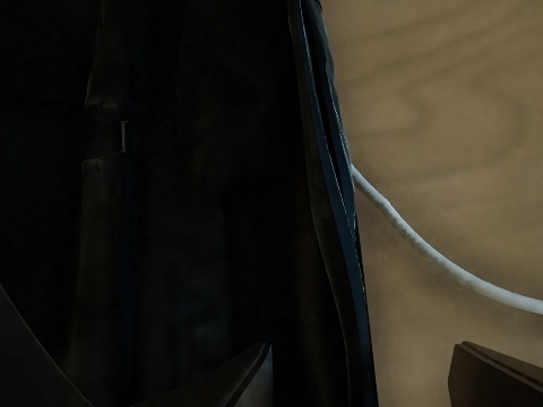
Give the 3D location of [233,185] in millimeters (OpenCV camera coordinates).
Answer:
(-8, -4, 156)

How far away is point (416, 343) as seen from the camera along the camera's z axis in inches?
6.60

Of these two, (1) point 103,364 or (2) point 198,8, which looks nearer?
(1) point 103,364

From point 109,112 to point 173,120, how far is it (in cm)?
1.5

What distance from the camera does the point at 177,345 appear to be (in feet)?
0.485

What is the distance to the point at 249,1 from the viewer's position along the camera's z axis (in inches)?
6.52

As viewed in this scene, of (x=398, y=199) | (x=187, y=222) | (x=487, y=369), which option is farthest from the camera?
(x=398, y=199)

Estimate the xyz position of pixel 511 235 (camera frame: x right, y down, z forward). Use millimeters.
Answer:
(59, 8, 173)

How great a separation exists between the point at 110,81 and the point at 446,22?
3.49 inches

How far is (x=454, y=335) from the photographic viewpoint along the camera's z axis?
6.60 inches

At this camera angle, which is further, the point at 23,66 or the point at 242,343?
the point at 23,66

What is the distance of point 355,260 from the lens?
138mm

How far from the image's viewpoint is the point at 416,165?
179mm

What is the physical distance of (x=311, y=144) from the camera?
0.140 meters

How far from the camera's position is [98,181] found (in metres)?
0.162

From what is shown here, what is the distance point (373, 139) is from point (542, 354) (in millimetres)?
66
